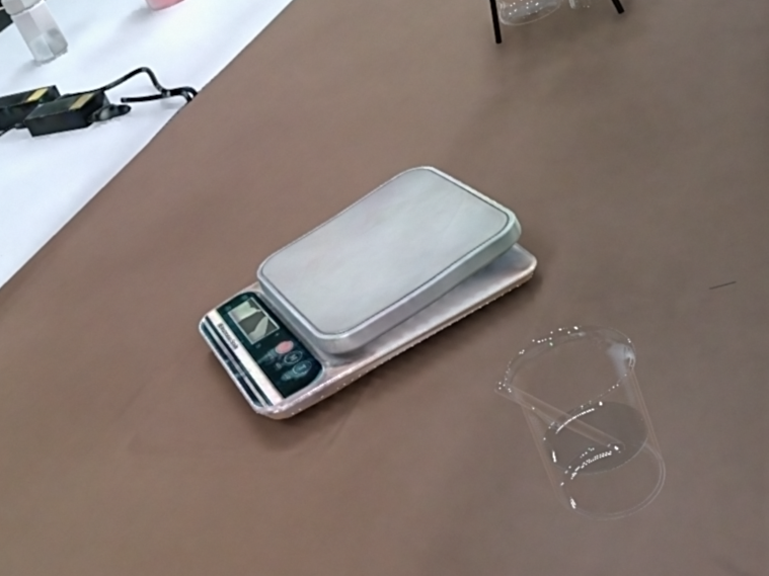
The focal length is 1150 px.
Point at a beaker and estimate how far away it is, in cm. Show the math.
Pixel: (598, 479)
Edges: (554, 331), (635, 511)
Size in the image = √((635 - 554)² + (511 - 331)²) = 197 px
Actual size ≈ 8.7 cm
Distance from the camera = focal length × actual size / size in the image = 1150 × 8.7 / 197 = 50.8 cm
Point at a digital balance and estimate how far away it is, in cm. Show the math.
Pixel: (382, 284)
Edges: (224, 366), (500, 205)
Size in the image = √((500 - 224)² + (366 - 205)²) = 320 px
Actual size ≈ 20.0 cm
Distance from the camera = focal length × actual size / size in the image = 1150 × 20.0 / 320 = 71.9 cm
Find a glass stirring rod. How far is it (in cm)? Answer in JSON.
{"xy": [539, 407], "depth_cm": 46.9}
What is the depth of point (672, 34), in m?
0.911
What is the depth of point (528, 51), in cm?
100.1
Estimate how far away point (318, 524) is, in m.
0.601
